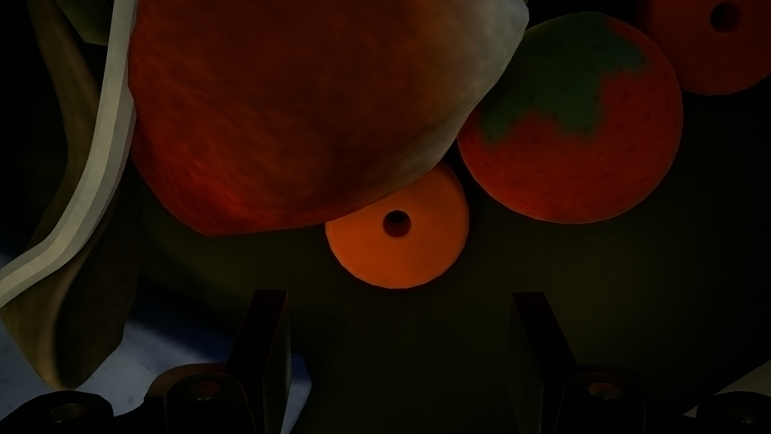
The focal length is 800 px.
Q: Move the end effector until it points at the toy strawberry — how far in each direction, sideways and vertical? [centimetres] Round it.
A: 4 to the right, then 5 up
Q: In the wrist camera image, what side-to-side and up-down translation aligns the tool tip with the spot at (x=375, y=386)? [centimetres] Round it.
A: 1 to the left, then 4 down
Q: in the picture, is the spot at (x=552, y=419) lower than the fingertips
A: yes
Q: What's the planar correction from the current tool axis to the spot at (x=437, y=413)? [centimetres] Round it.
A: 1 to the right, then 5 down
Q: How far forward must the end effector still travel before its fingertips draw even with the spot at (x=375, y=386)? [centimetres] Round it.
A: 5
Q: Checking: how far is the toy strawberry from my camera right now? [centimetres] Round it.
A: 16
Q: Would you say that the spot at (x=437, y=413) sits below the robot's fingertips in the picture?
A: yes
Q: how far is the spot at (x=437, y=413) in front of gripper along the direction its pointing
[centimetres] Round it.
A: 5
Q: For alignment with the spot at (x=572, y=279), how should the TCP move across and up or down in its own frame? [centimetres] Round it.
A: 5 to the right, then 1 down
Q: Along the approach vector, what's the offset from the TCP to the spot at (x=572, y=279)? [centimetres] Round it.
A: 5
